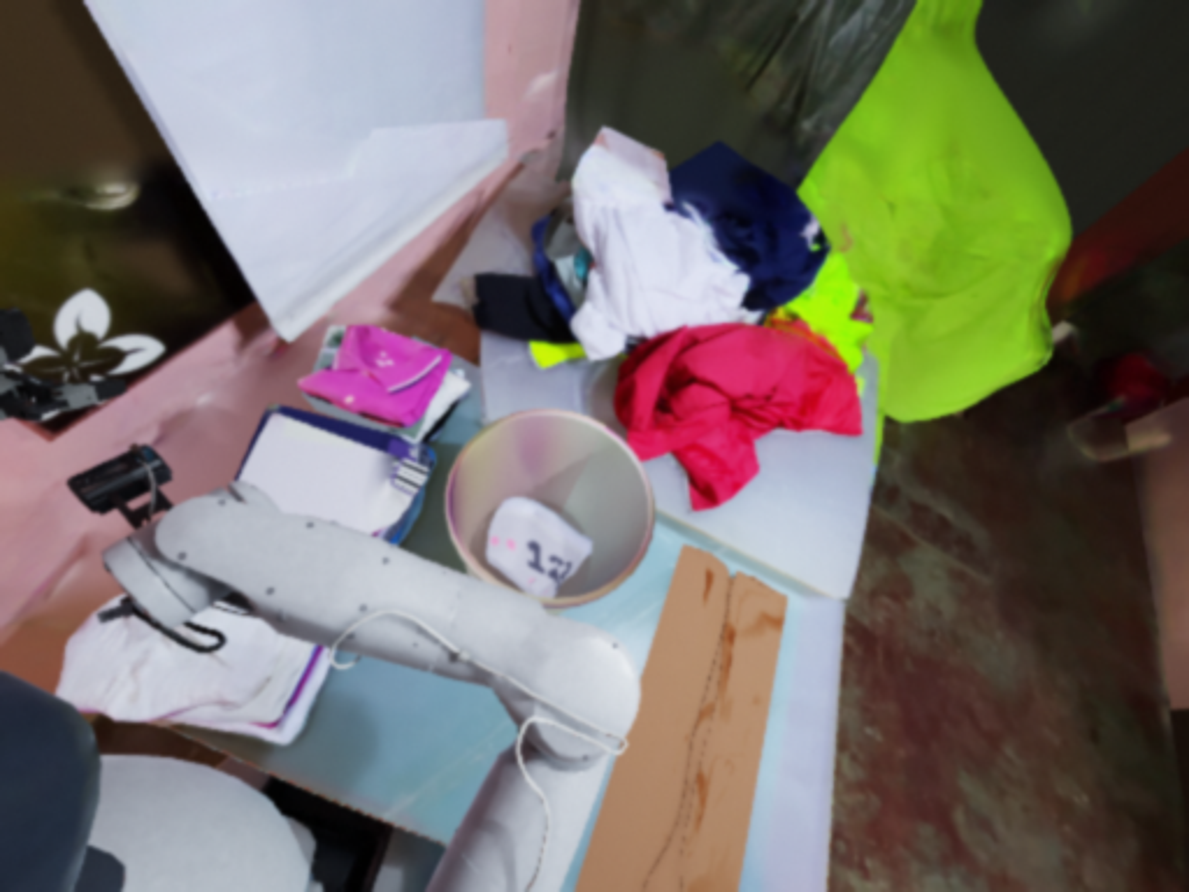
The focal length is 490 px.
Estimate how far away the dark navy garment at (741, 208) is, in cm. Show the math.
Real span: about 40.0 cm
Edges: (702, 151), (801, 294)
Span in pixels = sqrt((801 - 702)^2 + (294 - 151)^2) = 174 px
Depth = focal length * real span / span in pixels = 490 * 40.0 / 174 = 112.6 cm
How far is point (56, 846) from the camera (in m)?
0.170
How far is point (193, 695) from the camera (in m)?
0.619
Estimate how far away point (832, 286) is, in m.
1.185
